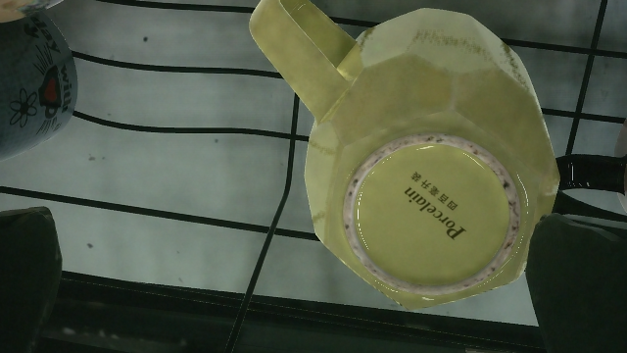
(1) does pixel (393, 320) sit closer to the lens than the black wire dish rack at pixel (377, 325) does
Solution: nope
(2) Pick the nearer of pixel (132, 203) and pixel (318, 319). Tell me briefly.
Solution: Pixel (318, 319) sits closer.
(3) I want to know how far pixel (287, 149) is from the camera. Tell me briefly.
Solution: Depth: 341 millimetres.
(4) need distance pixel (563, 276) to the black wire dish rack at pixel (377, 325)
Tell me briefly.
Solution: It comes to 133 millimetres.
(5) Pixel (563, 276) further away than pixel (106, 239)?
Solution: nope
